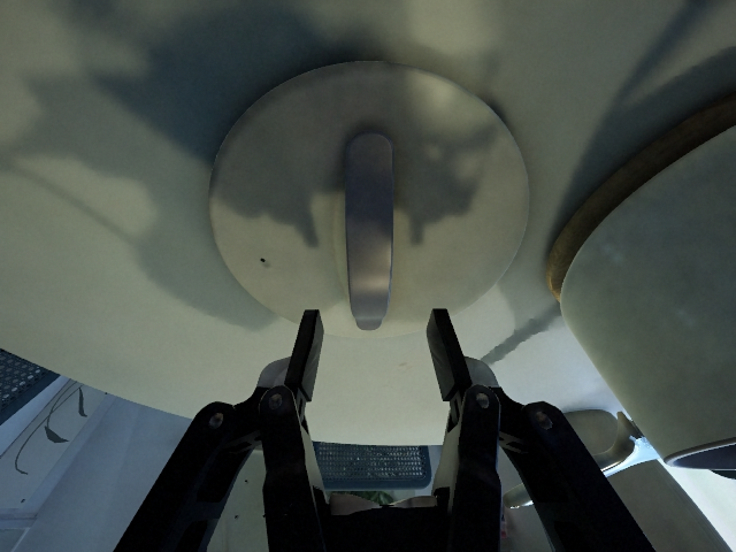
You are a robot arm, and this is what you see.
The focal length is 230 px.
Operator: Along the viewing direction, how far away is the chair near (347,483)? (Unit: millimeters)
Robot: 811
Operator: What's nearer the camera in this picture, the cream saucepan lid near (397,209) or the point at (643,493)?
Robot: cream saucepan lid near (397,209)
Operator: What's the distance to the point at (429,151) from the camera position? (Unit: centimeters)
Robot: 11.0
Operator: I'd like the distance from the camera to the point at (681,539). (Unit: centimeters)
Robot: 31.6
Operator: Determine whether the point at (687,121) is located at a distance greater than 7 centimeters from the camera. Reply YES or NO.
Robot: YES
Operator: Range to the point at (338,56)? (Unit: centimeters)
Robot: 9.9
